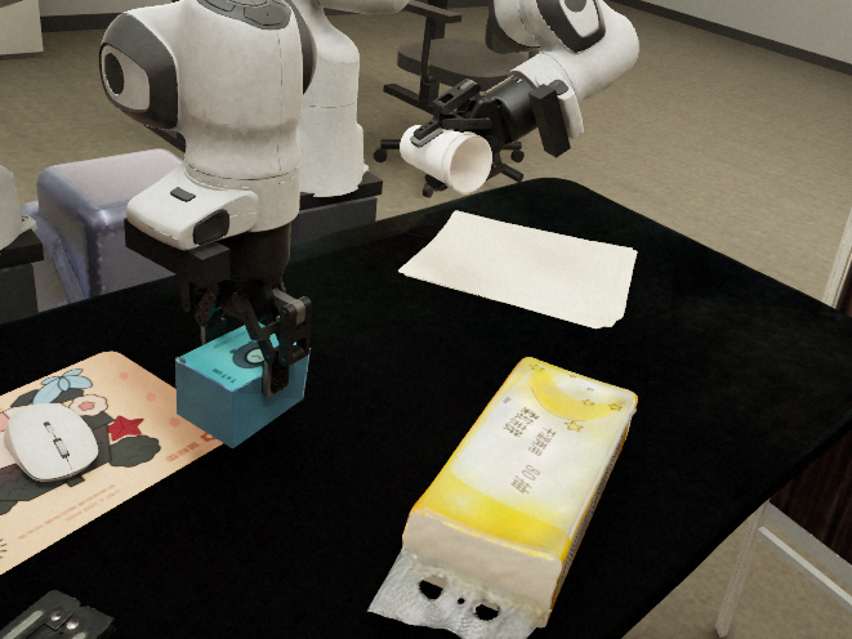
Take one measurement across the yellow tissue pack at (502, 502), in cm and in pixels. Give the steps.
Physical span: about 13.3 cm
Edges: (438, 475), (582, 537)
Span in the image = sqrt((582 - 438)^2 + (537 - 475)^2) = 157 px
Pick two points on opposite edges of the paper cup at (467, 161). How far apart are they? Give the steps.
Physical span: about 7.4 cm
Edges: (467, 136), (467, 194)
Span in the image = 194 - 136 = 58 px
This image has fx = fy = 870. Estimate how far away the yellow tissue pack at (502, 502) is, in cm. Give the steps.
Distance from the camera = focal length * physical span / span in the image = 870 * 13.3 / 157 = 73.7 cm
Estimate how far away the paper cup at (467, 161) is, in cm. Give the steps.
Distance from the camera = focal length * physical span / span in the image = 870 * 7.4 / 58 = 111.0 cm
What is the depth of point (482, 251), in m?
1.280
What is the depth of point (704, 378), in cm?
107.6
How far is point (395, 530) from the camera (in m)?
0.778
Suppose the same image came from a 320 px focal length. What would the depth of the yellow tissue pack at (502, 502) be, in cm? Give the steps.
Distance from the camera = focal length * physical span / span in the image = 320 * 13.3 / 157 = 27.1 cm
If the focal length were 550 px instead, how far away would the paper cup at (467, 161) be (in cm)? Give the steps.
Distance from the camera = focal length * physical span / span in the image = 550 * 7.4 / 58 = 70.2 cm
